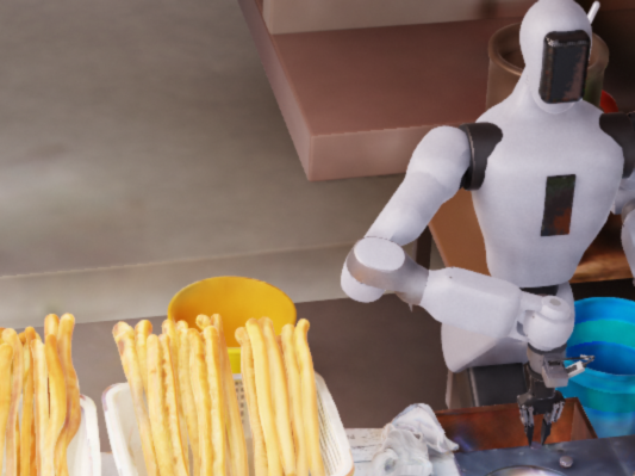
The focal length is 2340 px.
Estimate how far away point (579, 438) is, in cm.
491.4
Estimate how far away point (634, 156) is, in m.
4.671
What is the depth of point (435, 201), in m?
4.563
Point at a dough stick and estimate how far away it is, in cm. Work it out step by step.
Location: (272, 427)
Edges: (257, 400), (289, 395)
Apparent size = √((289 − 257)² + (400 − 395)²) = 32 px
Actual size ≈ 6.1 cm
Distance = focal length × actual size / apparent size = 2340 × 6.1 / 32 = 446.1 cm
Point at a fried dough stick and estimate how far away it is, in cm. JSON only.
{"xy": [132, 350], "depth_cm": 446.2}
